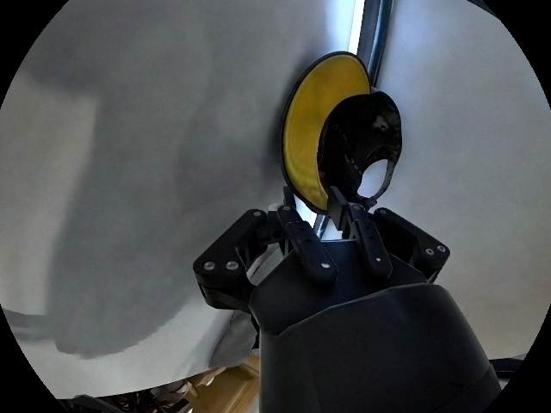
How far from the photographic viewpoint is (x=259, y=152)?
0.445ft

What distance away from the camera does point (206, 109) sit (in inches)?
2.98

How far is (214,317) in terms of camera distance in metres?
0.189

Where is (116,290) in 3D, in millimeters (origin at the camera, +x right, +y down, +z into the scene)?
(-70, 37, 64)

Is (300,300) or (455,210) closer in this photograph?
(300,300)

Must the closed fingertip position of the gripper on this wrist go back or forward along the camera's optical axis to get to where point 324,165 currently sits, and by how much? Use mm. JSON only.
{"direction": "forward", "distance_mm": 153}

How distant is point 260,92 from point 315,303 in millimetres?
110

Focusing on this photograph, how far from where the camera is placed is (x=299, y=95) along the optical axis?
0.434 feet

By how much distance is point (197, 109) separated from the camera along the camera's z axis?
0.071 meters

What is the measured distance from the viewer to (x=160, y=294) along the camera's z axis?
0.094 m

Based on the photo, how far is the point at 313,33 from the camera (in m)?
0.120

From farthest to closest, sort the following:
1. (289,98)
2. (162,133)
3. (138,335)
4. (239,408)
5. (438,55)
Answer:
(239,408), (438,55), (289,98), (138,335), (162,133)

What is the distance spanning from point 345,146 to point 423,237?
25.5 cm

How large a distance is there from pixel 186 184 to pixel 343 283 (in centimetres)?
8.0

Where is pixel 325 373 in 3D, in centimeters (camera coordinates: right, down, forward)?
(1.0, 3.3, 2.9)

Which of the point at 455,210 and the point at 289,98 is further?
the point at 455,210

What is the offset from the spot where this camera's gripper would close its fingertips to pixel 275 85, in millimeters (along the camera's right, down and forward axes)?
(-29, -69, -58)

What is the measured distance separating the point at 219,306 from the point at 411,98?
0.350 meters

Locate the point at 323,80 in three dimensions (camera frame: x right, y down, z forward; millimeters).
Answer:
(39, -104, 140)

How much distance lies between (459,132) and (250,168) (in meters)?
0.328

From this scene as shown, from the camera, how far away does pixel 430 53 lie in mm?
163

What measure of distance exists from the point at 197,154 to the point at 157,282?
7.0 centimetres

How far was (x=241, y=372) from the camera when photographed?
1056 millimetres

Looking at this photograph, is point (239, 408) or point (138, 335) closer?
point (138, 335)

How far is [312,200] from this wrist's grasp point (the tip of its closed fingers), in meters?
0.008

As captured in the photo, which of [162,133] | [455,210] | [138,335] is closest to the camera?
[162,133]

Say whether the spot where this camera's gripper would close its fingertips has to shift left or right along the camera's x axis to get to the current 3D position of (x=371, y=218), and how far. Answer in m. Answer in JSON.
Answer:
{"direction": "right", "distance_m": 0.035}
